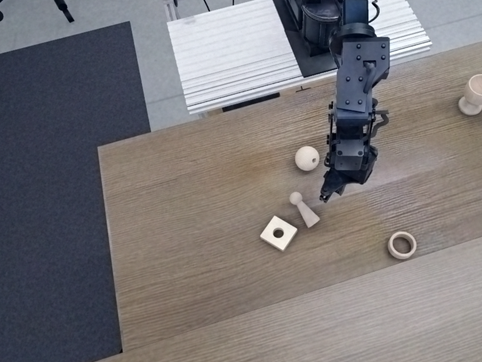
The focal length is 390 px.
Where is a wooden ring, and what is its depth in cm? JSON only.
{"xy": [399, 256], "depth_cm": 59.4}
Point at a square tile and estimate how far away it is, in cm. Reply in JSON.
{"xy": [276, 225], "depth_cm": 62.6}
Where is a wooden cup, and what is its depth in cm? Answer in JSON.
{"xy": [473, 90], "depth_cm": 67.2}
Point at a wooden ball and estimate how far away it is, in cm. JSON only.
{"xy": [308, 158], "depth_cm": 63.7}
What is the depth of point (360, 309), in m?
0.448
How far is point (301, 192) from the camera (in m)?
0.656
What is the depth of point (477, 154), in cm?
66.7
